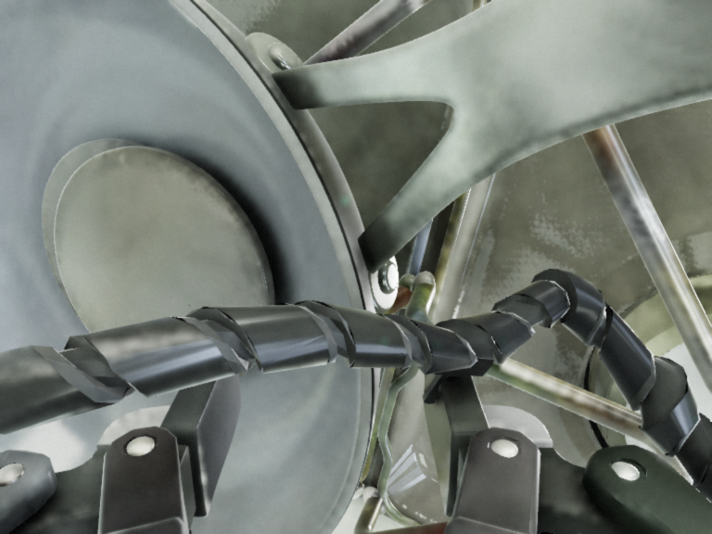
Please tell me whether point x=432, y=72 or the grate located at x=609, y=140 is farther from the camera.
The grate located at x=609, y=140

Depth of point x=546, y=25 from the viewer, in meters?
Roughly 0.074 m

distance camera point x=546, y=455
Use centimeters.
Roughly 10.5 cm

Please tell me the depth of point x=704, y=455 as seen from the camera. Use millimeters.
Roughly 109 mm

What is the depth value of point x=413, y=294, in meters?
Roughly 0.195 m

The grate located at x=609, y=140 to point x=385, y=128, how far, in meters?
Roughly 0.099 m

